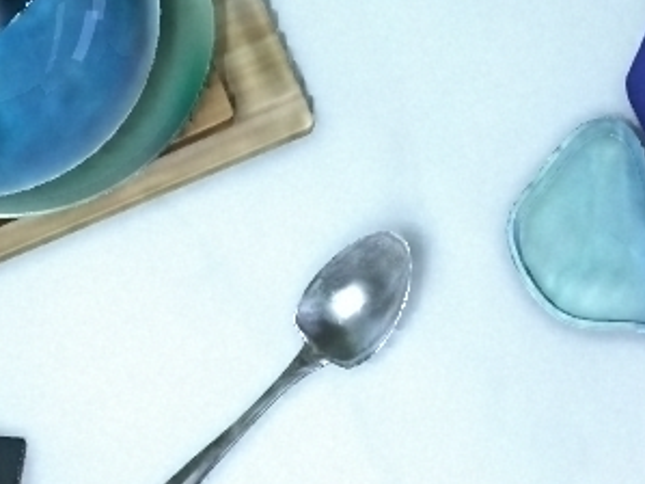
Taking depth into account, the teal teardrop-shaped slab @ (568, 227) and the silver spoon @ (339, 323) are 0.13 m apart.
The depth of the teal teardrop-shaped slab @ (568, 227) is 2.16 m.
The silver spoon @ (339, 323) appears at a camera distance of 2.14 m.
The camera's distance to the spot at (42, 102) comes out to 2.06 m.
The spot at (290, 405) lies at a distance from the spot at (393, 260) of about 0.09 m.
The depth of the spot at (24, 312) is 2.16 m.
